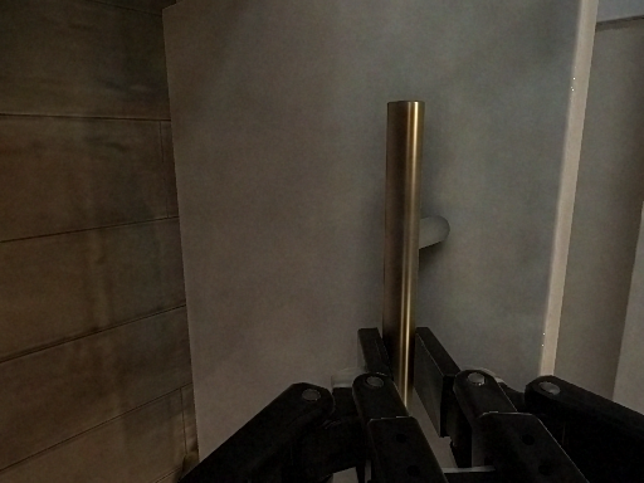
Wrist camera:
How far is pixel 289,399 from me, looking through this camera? 11.4 centimetres
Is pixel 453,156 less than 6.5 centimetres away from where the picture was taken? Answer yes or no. No
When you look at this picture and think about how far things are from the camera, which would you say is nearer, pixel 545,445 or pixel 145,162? Pixel 545,445
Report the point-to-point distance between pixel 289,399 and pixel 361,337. 4.9 centimetres
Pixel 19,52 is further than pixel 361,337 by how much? 53.4 centimetres
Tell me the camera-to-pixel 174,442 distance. 101.4 centimetres
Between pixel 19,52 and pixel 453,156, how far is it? 79.5 centimetres
